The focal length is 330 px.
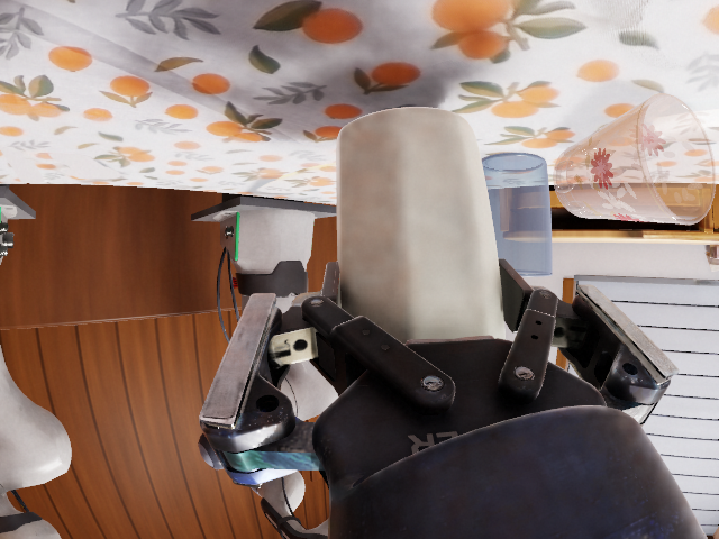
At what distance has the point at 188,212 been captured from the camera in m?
0.81

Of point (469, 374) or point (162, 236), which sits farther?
point (162, 236)

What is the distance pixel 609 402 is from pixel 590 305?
0.04m

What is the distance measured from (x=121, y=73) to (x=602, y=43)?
0.20 m

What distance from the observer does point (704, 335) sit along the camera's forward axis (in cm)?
98.5

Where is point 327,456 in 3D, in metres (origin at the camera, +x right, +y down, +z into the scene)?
(-0.007, 0.042, 0.066)

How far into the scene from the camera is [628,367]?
77 millimetres

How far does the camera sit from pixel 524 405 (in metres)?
0.07

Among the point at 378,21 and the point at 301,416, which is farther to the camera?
the point at 301,416

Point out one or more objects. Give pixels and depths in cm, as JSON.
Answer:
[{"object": "translucent floral cup", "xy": [617, 180], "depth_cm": 12.5}]

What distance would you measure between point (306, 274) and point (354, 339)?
17.52 inches

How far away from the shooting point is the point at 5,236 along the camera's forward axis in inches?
10.31

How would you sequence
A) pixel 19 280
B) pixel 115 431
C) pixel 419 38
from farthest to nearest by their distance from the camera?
1. pixel 115 431
2. pixel 19 280
3. pixel 419 38

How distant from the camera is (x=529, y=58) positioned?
104 mm

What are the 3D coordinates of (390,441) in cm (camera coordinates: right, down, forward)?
(0.7, 3.9, 6.7)

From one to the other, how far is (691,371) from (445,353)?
6.571 feet

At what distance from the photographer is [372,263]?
0.13 meters

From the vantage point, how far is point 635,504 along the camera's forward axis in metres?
0.02
